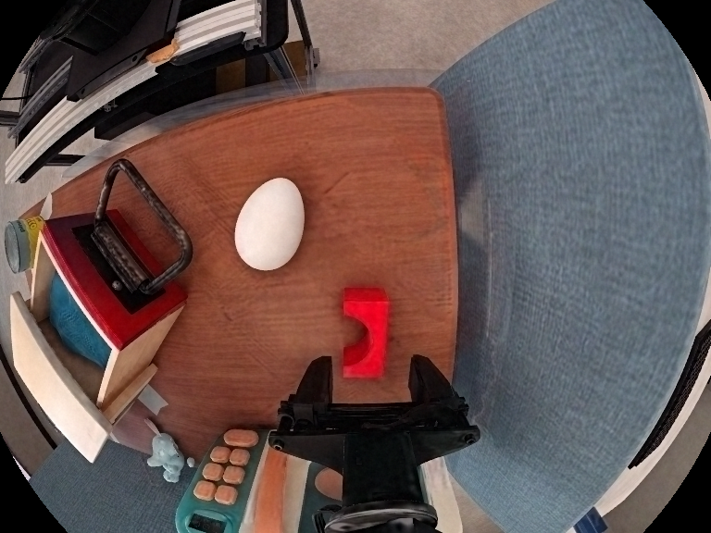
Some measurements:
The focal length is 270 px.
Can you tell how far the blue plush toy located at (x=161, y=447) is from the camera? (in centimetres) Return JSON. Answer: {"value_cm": 21.4}
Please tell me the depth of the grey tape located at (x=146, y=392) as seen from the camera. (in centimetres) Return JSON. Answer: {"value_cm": 22.1}
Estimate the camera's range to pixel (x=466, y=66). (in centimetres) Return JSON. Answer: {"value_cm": 19.2}
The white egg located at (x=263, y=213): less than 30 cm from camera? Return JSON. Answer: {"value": true}
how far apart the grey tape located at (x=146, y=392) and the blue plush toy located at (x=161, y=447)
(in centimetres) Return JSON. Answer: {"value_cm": 7.4}
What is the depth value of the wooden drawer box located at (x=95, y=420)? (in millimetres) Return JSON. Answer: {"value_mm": 113}
